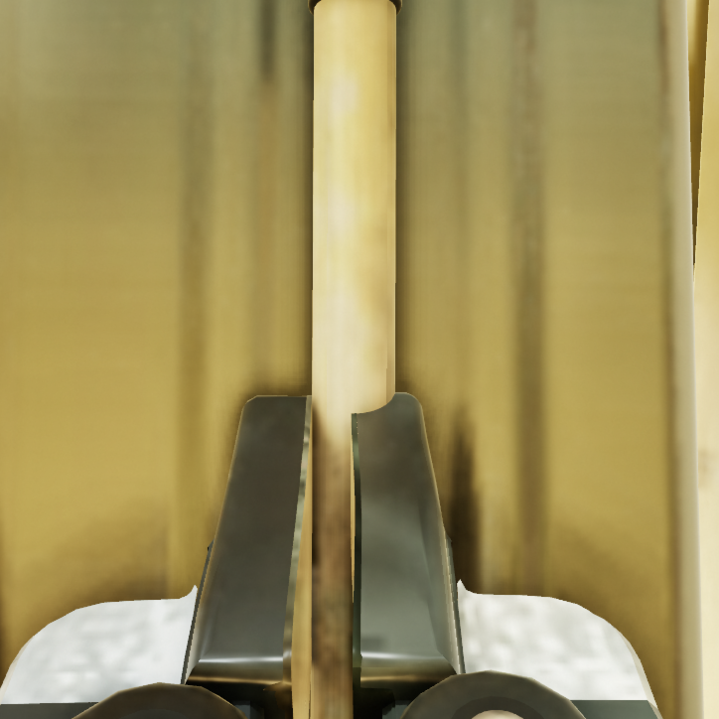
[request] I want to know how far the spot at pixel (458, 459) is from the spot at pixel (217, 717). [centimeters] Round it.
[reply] 5 cm
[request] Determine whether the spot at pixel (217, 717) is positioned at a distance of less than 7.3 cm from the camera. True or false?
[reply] True
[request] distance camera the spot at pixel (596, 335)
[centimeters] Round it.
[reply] 10 cm
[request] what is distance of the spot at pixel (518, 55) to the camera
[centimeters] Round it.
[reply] 10 cm
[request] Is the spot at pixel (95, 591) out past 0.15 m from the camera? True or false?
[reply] False
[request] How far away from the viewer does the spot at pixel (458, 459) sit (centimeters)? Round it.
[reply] 10 cm
